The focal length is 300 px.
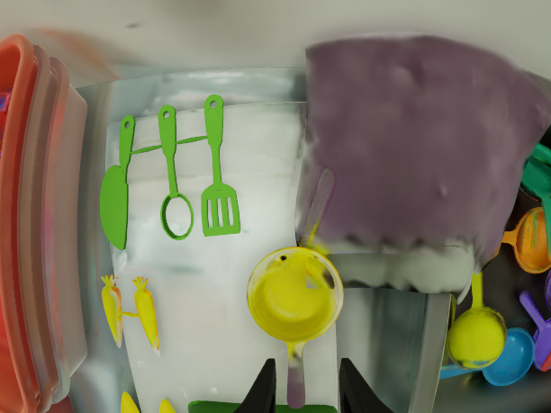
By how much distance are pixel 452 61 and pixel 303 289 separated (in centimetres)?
13.2

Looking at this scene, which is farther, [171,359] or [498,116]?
[171,359]

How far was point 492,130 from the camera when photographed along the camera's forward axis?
11.3cm

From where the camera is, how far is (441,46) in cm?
10.9

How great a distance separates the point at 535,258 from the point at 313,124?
0.17 meters

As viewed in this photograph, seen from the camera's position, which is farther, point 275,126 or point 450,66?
point 275,126

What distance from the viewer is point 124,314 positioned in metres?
0.15

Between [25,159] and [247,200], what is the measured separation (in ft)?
0.38

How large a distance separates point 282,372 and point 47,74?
0.669 ft

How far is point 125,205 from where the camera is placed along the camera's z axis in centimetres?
15.8

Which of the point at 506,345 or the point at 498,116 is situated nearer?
the point at 498,116

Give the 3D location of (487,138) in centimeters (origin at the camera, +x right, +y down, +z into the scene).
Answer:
(9.5, -3.3, 11.2)

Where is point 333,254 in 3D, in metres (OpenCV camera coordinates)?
(0.028, 0.023, 0.145)

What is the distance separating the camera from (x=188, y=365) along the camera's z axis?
6.05 inches

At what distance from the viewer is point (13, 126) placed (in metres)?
0.10

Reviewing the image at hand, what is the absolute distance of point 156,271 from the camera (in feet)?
0.52

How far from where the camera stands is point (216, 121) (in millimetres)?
157
